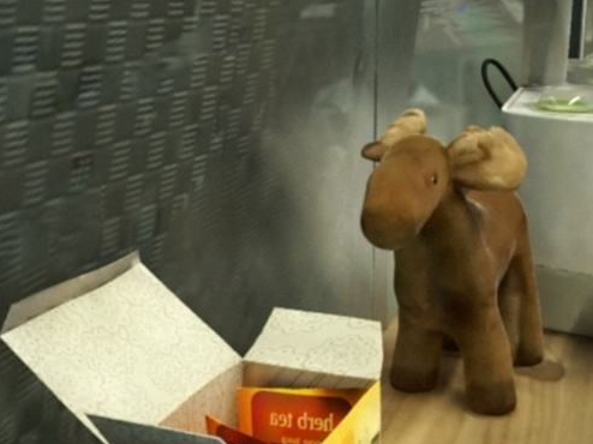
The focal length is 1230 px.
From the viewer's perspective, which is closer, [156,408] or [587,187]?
[156,408]

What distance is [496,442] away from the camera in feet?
2.171

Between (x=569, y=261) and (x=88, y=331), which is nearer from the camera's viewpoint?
(x=88, y=331)

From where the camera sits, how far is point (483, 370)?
0.687m

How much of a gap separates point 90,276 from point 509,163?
0.237 meters

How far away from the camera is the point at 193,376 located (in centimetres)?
53.8

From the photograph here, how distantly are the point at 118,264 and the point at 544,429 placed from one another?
265 mm

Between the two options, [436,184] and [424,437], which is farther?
[424,437]

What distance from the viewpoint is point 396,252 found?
667mm

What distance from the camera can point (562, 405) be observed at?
0.708m

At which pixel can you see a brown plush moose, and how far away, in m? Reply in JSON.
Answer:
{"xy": [492, 298], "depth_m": 0.682}

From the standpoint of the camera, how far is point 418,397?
715 mm

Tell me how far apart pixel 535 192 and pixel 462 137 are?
0.580 ft

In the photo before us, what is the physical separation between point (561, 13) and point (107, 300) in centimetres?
45.4

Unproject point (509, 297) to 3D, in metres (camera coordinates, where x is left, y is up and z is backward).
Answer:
(-0.128, -0.045, -0.748)

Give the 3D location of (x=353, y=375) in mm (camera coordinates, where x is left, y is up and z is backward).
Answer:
(-25, -68, -547)

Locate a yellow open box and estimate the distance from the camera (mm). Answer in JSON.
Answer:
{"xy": [125, 373], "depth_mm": 512}

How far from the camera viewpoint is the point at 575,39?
1.944m

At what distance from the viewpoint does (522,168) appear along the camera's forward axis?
2.156 ft
